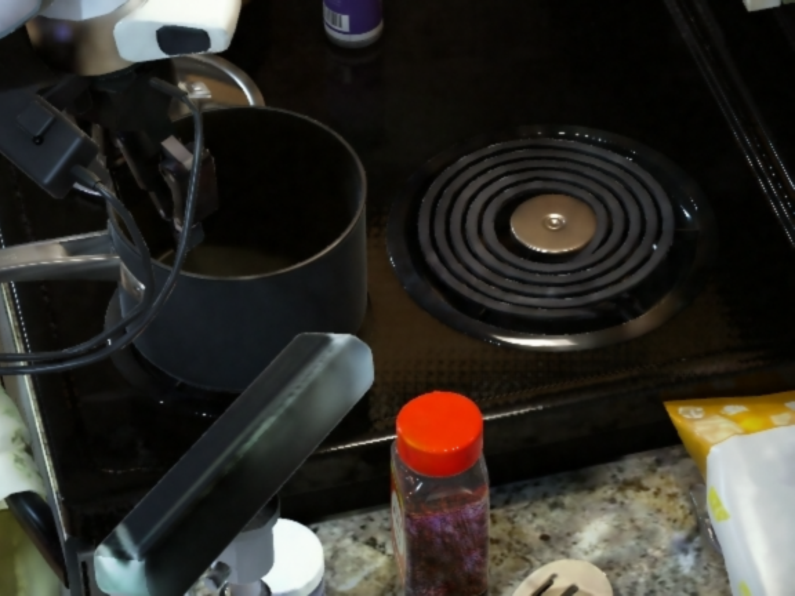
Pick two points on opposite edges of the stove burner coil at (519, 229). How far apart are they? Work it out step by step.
Real span ≈ 18.2 cm
Edges: (418, 231), (674, 228)
Span in the image = √((674 - 418)² + (231 - 228)²) = 256 px
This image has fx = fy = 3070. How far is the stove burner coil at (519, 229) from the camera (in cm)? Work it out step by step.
Distance = focal length × real span / span in the image = 3070 × 18.2 / 256 = 218.3 cm
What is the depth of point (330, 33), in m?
2.357
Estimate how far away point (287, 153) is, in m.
2.142
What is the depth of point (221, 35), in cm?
180.8
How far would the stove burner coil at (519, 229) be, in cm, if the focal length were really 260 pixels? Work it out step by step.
Distance = focal length × real span / span in the image = 260 × 18.2 / 256 = 18.5 cm
